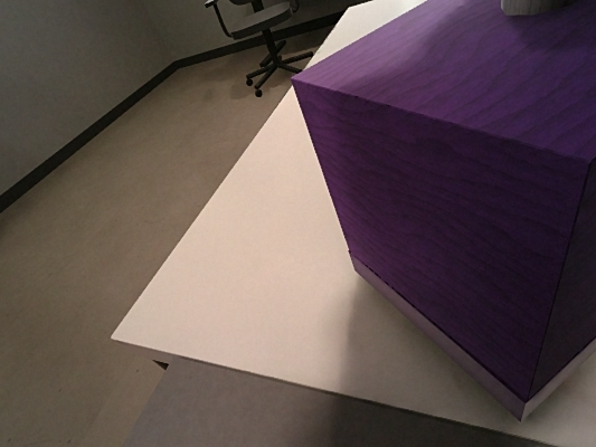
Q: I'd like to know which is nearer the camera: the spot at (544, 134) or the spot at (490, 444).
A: The spot at (544, 134)
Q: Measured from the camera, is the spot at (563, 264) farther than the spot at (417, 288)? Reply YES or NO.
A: NO
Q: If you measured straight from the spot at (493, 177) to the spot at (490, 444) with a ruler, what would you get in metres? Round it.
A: About 0.12 metres
